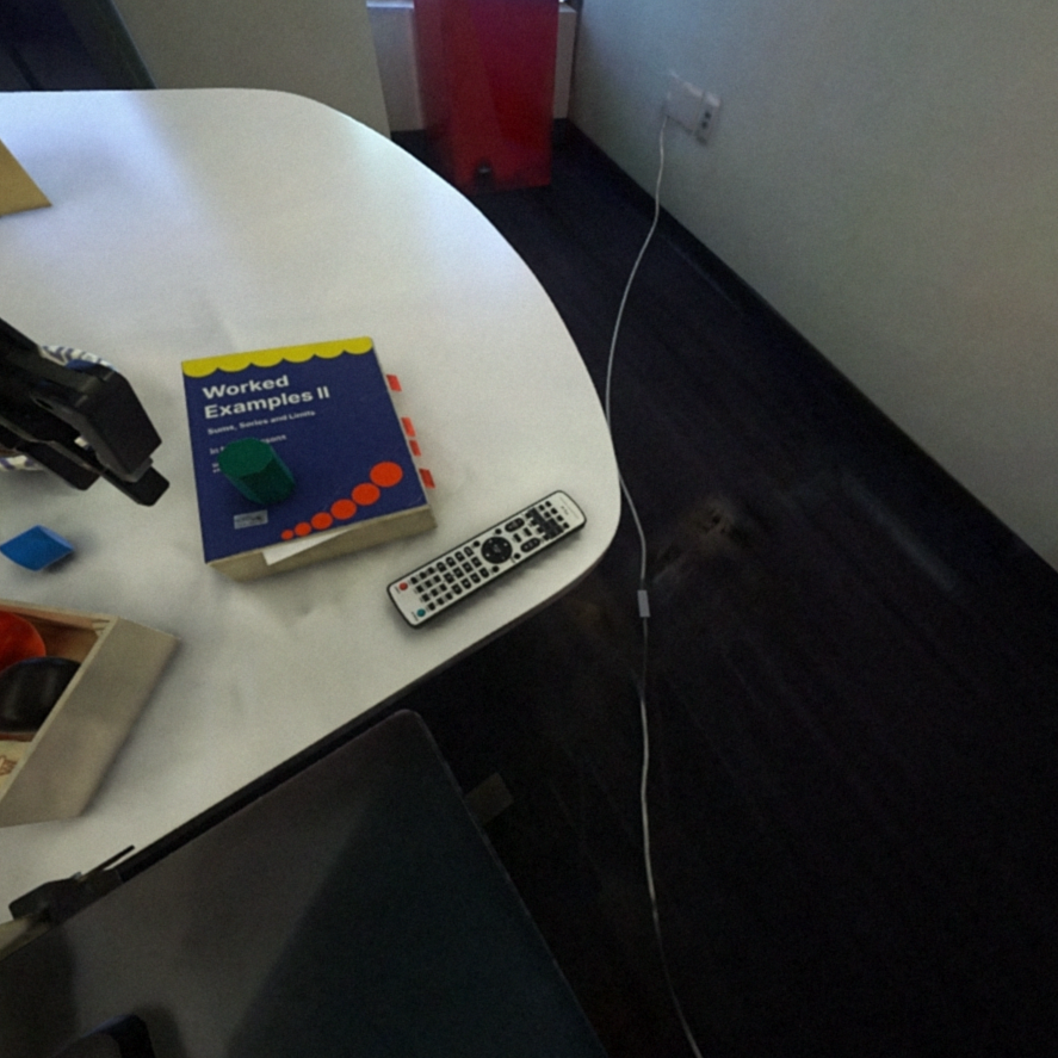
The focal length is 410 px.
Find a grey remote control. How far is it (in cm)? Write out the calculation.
Pixel: (409, 592)
Edge pixels: (398, 610), (574, 501)
Size in pixels = √((574 - 398)² + (610 - 501)²) = 207 px
True size ≈ 20.4 cm
Depth = focal length × true size / size in pixels = 410 × 20.4 / 207 = 40.4 cm
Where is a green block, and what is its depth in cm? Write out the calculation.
Pixel: (266, 483)
Edge pixels: (238, 489), (275, 452)
Size in pixels = √((275 - 238)² + (489 - 452)²) = 52 px
True size ≈ 4.5 cm
Depth = focal length × true size / size in pixels = 410 × 4.5 / 52 = 35.5 cm
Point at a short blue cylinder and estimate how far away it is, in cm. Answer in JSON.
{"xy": [45, 550], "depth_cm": 34.3}
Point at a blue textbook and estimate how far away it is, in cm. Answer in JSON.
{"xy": [362, 457], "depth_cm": 39.9}
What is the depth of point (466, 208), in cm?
67.4
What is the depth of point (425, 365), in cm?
51.8
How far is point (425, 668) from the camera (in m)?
0.37
